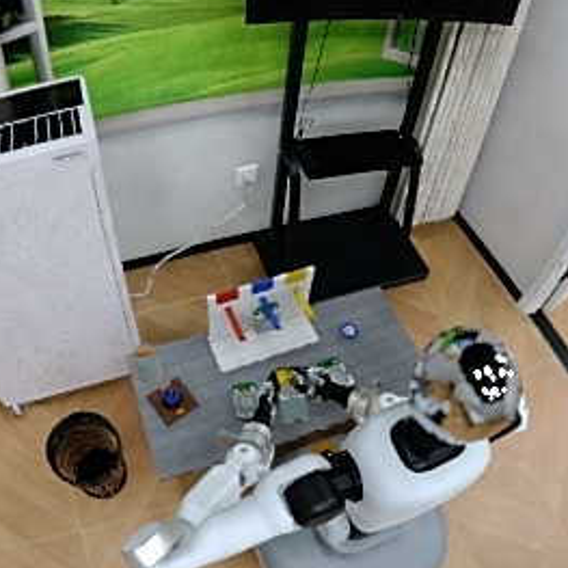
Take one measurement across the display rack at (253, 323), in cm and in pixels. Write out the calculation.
Physical size ≈ 33.9 cm
Edges: (209, 336), (310, 307)
Size in the image = √((310 - 209)² + (336 - 307)²) = 105 px
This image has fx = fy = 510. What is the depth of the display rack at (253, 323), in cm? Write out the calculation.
Depth = focal length · physical size / size in the image = 510 · 33.9 / 105 = 164.7 cm
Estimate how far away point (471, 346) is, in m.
0.656
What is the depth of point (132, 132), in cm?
164.7
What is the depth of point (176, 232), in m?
2.102
